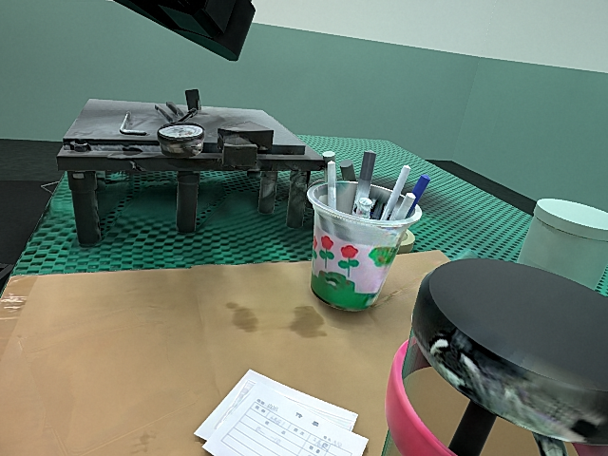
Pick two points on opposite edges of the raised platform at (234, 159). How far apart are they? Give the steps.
Physical size ≈ 37.1 cm
Edges: (66, 172), (334, 152)
Size in the image = √((334 − 66)² + (172 − 152)²) = 269 px
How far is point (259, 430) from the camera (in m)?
0.337
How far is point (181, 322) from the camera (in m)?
0.449
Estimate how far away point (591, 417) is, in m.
0.131
